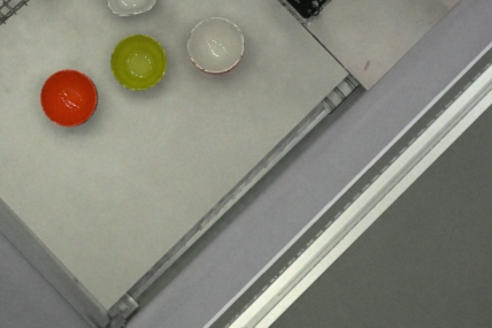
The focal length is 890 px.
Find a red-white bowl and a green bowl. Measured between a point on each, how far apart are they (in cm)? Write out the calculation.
Red-white bowl: pixel (214, 51), depth ≈ 181.7 cm
Green bowl: pixel (128, 60), depth ≈ 183.3 cm
Difference across the image ≈ 17.9 cm
Depth difference = 183.3 - 181.7 = 1.6 cm
Total distance = √(difference across the image² + depth difference²) = √(17.9² + 1.6²) = 18.0 cm
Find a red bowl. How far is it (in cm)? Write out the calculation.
Position in the image: (58, 98)
Edges: (48, 118), (88, 78)
Size in pixels = √((88 - 48)² + (118 - 78)²) = 57 px
Actual size ≈ 11.3 cm
Depth = focal length × actual size / size in pixels = 890 × 11.3 / 57 = 176.4 cm
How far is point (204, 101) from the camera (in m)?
1.835
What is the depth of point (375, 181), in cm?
94.5
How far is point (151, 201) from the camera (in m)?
1.818
